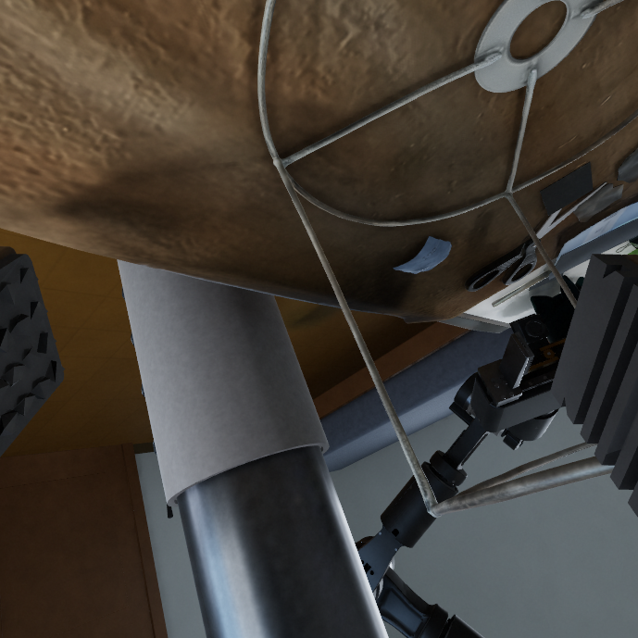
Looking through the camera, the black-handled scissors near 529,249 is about five hundred sixteen millimetres away.
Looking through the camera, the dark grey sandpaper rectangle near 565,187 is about four hundred twenty-seven millimetres away.
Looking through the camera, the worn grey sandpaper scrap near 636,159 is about four hundred twenty-seven millimetres away.
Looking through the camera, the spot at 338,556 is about four hundred twenty-five millimetres away.
